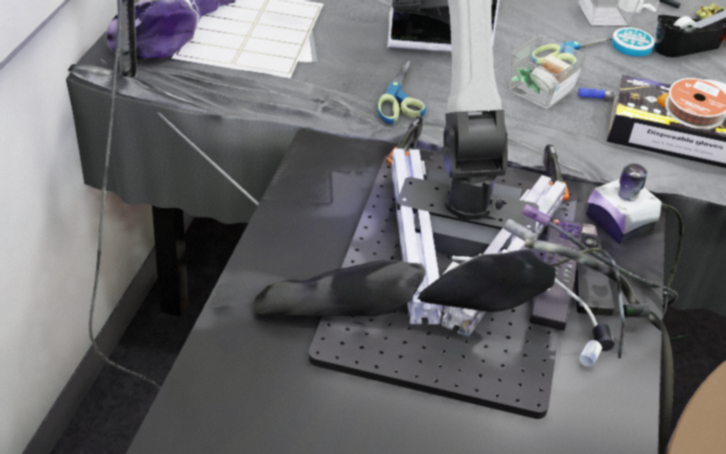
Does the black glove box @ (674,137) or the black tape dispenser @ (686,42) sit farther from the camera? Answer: black tape dispenser
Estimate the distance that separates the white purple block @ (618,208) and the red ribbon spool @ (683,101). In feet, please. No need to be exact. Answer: 1
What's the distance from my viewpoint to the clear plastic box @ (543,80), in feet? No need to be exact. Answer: 6
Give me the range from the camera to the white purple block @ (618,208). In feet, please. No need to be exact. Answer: 5
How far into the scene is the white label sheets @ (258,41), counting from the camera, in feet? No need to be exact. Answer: 6
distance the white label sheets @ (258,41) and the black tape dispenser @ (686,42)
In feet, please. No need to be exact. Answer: 3
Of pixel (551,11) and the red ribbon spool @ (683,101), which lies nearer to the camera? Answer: red ribbon spool @ (683,101)
